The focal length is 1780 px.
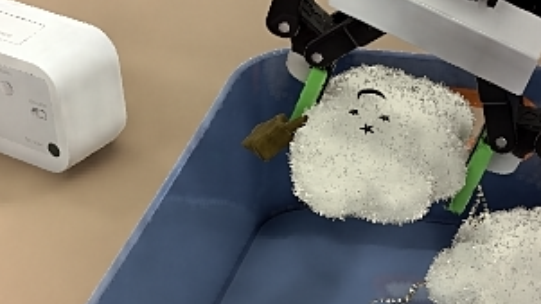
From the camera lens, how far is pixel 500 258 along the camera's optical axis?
0.772 meters

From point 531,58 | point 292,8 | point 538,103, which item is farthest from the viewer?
point 538,103

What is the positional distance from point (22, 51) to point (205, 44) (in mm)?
170

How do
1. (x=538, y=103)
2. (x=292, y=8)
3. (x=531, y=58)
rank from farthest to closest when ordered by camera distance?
(x=538, y=103) → (x=292, y=8) → (x=531, y=58)

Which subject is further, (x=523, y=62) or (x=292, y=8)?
(x=292, y=8)

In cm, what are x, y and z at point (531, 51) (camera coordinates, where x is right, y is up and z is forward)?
(8.8, 3.4, 60.5)

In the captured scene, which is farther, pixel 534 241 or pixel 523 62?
pixel 534 241

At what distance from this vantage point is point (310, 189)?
72.8cm

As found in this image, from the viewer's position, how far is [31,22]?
94.1cm

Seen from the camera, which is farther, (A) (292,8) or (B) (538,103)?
(B) (538,103)

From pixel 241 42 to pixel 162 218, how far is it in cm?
33.1

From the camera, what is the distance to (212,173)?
0.805 metres

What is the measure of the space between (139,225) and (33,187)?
0.720 feet

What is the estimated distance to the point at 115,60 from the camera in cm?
93.5

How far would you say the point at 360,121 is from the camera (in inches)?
29.48

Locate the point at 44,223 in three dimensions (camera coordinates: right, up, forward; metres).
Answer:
(-0.115, -0.036, 0.902)

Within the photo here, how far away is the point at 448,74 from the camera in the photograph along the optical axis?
0.837 meters

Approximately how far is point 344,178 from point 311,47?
59mm

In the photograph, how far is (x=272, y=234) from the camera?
0.868 m

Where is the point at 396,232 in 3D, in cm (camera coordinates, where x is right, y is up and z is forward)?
(6.1, -3.9, 86.3)

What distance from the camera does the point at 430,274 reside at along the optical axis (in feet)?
2.575

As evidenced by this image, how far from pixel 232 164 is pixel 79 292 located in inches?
3.81
